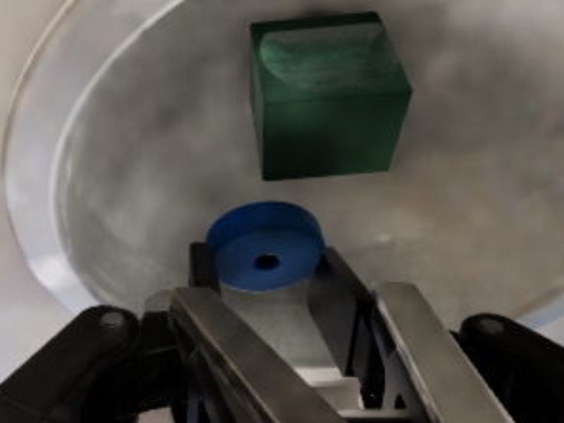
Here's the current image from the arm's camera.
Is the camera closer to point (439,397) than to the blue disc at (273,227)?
Yes
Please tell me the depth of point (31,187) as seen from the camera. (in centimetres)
10.7 cm
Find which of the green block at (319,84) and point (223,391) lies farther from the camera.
The green block at (319,84)
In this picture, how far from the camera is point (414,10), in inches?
6.2 in
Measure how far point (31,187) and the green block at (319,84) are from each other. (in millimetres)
74 mm
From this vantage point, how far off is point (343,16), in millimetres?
155 mm
